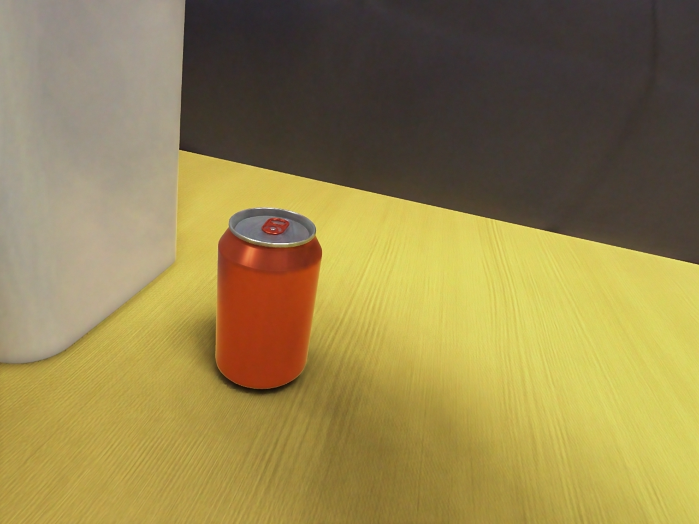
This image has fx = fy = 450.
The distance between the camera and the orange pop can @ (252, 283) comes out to twenty-seven centimetres.
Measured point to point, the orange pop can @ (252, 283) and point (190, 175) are forty-six centimetres apart.
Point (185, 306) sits thirty-eight centimetres from the camera.
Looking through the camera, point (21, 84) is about twenty-three centimetres away.
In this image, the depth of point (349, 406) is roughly thirty-one centimetres.
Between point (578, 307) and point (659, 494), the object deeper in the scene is point (578, 307).
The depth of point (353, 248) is fifty-four centimetres.
